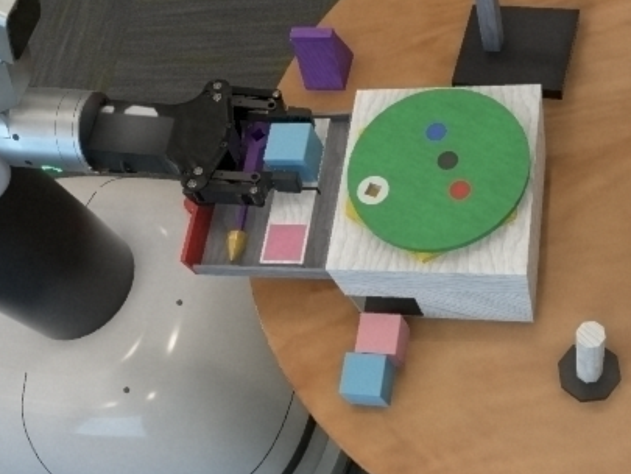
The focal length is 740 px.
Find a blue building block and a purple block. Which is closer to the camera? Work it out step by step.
Blue building block: pixel (366, 370), depth ≈ 50.6 cm
Purple block: pixel (320, 55), depth ≈ 61.0 cm
Comparison: 50.6 < 61.0
Closer to the camera: blue building block
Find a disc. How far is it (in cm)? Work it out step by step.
Position in the image: (446, 173)
Edge pixels: (356, 211), (523, 128)
Apparent size = √((523 - 356)² + (211 - 128)²) = 186 px
Actual size ≈ 12.0 cm
Depth = focal length · actual size / apparent size = 740 · 12.0 / 186 = 47.7 cm
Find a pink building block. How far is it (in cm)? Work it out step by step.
Position in the image: (390, 331)
Edge pixels: (358, 335), (408, 342)
Apparent size = √((408 - 358)² + (342 - 335)²) = 50 px
Actual size ≈ 3.7 cm
Depth = focal length · actual size / apparent size = 740 · 3.7 / 50 = 54.8 cm
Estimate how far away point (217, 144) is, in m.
0.507
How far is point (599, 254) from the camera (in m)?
0.533
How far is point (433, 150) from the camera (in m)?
0.480
